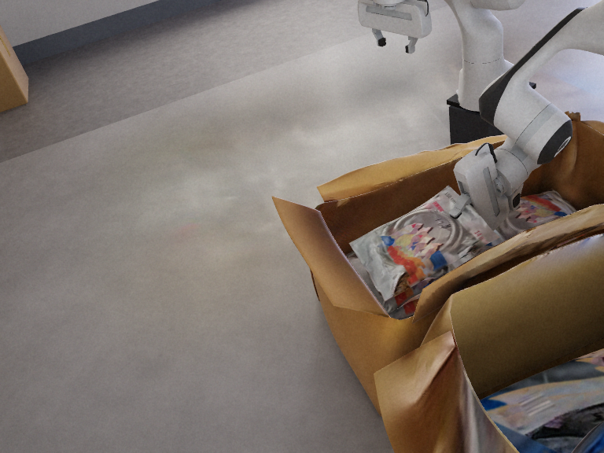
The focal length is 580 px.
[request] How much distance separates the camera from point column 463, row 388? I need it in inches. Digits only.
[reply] 33.1
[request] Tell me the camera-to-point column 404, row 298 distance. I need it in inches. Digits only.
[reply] 45.0
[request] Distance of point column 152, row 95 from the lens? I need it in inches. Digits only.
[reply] 108.8
